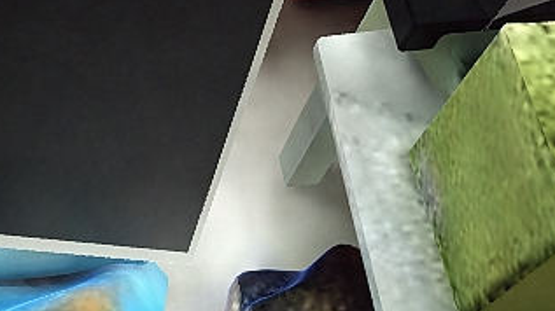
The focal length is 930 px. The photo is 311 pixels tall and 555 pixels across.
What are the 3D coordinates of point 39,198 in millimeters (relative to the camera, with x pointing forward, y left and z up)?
(220, 57, -10)

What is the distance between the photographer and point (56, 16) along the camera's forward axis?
0.518 ft

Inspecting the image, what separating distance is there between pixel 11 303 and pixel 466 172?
0.17 metres

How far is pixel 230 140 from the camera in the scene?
197mm

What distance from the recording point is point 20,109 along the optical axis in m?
0.18

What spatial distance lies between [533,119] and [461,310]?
0.271ft

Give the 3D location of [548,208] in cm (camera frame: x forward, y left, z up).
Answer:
(28.6, -7.8, -1.6)

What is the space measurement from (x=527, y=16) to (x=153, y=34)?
241 millimetres

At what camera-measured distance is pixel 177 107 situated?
184mm

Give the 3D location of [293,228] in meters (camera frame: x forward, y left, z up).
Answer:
(0.432, -0.007, -0.033)

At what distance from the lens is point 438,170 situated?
346 mm

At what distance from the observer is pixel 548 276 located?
30.1cm

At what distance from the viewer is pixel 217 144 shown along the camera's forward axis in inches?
7.75

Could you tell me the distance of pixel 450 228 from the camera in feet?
1.12

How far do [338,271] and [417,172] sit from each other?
48 millimetres

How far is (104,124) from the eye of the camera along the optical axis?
190 mm
